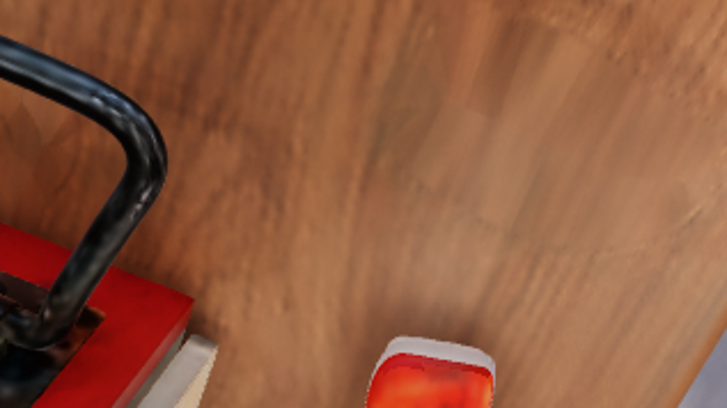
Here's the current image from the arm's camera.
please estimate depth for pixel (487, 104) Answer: Approx. 6.8 inches
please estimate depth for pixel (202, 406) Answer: Approx. 8.6 inches
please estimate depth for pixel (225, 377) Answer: Approx. 8.4 inches
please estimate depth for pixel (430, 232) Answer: Approx. 7.4 inches
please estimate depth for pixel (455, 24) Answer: Approx. 6.7 inches
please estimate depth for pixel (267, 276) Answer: Approx. 7.9 inches
